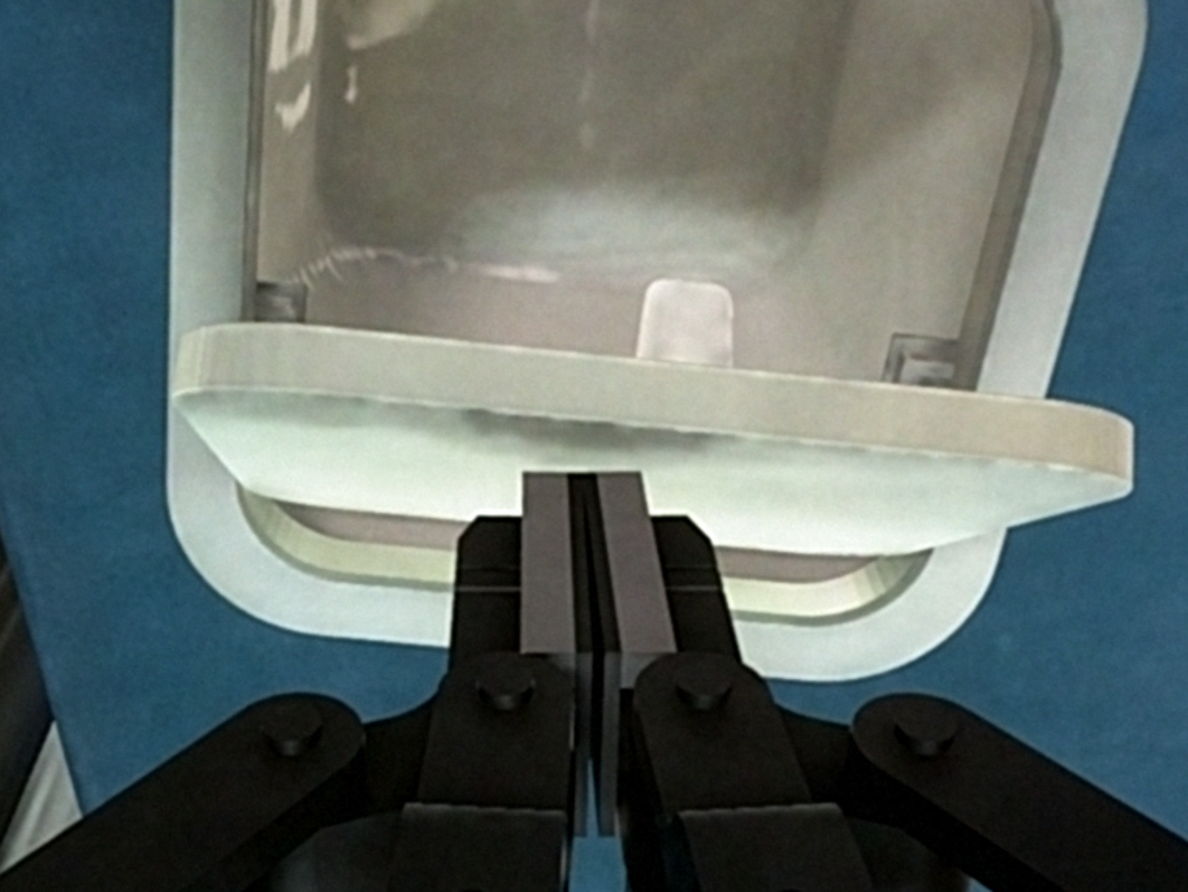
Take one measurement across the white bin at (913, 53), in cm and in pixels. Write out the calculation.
Physical size ~ 13.9 cm
Opposite edges: (170, 192), (1094, 223)
Size in pixels = sqrt((1094 - 170)**2 + (223 - 192)**2) = 925 px
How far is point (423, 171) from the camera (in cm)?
40.3
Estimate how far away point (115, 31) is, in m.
0.390
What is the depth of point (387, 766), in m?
0.134
